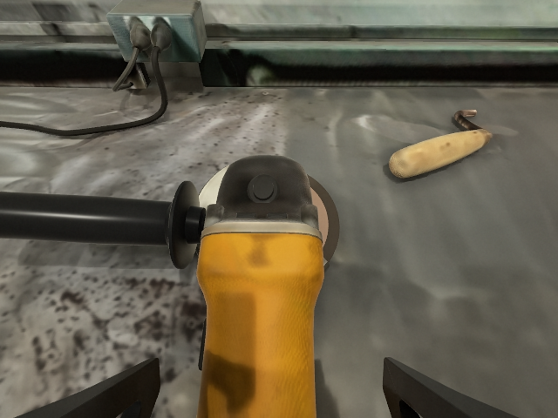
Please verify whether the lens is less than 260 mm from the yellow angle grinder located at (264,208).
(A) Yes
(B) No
(A) Yes
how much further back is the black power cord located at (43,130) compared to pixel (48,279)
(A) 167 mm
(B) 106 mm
(B) 106 mm
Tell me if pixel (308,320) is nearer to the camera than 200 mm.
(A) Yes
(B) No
(A) Yes
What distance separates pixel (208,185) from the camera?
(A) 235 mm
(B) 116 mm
(A) 235 mm
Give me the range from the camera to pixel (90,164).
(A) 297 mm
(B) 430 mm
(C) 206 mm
(A) 297 mm
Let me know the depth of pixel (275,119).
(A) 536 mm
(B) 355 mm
(B) 355 mm
